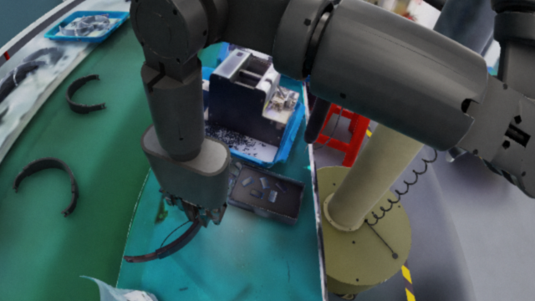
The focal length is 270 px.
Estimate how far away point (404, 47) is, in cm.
12.4
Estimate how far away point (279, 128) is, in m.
0.639
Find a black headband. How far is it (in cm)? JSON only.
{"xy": [187, 238], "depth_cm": 38.9}
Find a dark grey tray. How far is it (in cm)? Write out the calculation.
Pixel: (238, 197)
Opposite edges: (234, 183), (300, 205)
Span in the image = √((300 − 234)² + (205 − 183)²) = 70 px
True span ≈ 15.0 cm
Distance from the camera = focal length × true span / span in the image = 270 × 15.0 / 70 = 57.9 cm
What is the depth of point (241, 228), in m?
0.516
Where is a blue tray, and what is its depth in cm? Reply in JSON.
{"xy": [262, 157], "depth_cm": 65.0}
